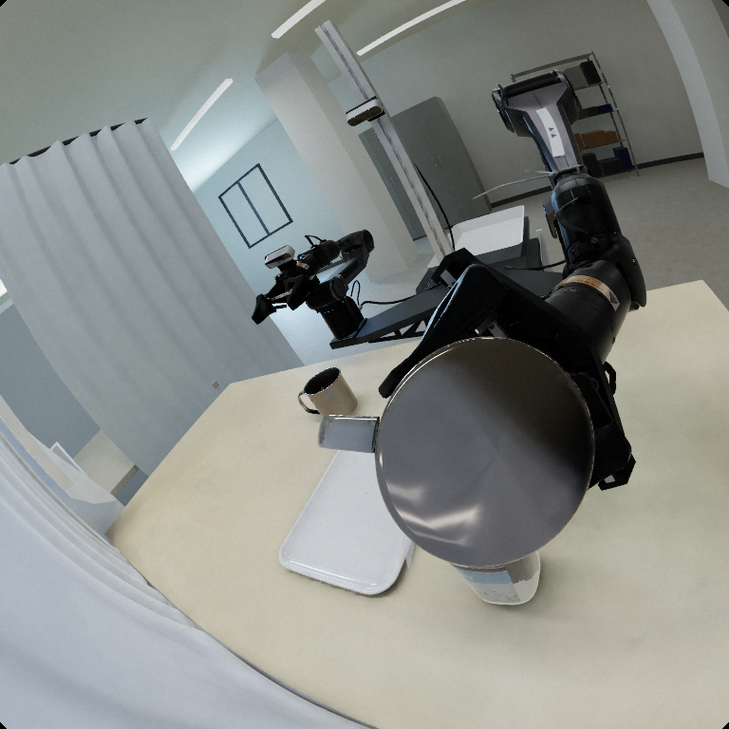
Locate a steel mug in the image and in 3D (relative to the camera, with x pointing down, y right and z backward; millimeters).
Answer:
(481,443), at (25, 37, -105)

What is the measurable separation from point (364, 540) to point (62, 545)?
380 mm

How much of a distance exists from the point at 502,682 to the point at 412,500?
272 millimetres

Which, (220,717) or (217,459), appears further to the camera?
(217,459)

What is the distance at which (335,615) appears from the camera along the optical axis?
0.334 m

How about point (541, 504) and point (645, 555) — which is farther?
point (645, 555)

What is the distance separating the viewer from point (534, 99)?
0.888 feet

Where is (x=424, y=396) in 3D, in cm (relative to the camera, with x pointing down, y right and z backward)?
(1.0, 1.9, -11.0)

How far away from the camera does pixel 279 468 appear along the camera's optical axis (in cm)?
63.9

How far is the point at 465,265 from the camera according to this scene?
18.4 centimetres

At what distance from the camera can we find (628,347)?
1.430 feet

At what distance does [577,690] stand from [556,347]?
28.3 centimetres

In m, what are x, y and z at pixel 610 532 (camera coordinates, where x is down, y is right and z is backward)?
(0.167, 0.244, -0.261)

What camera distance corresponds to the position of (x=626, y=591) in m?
0.205

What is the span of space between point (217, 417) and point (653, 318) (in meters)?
1.125

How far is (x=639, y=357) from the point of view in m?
0.410

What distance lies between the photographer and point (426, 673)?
236 millimetres
